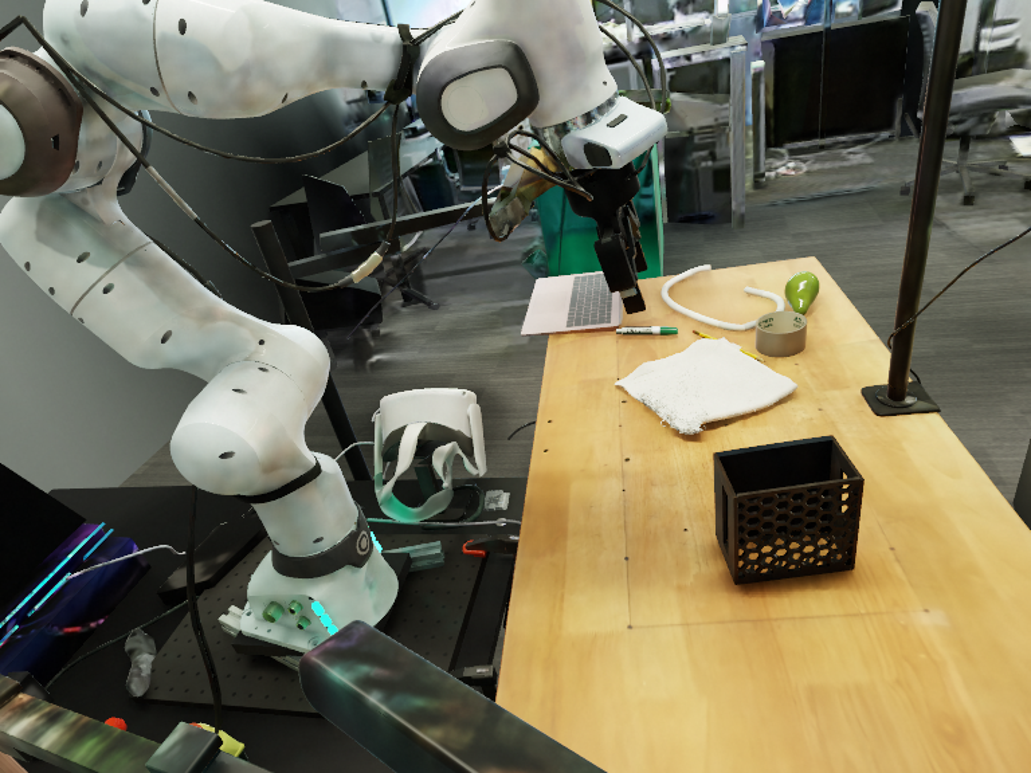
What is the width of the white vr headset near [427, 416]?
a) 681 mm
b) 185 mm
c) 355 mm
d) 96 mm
b
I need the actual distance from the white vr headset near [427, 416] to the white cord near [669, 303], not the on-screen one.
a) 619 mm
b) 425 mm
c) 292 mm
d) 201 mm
a
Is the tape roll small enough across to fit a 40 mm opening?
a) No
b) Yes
a
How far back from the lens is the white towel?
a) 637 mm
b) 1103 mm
b
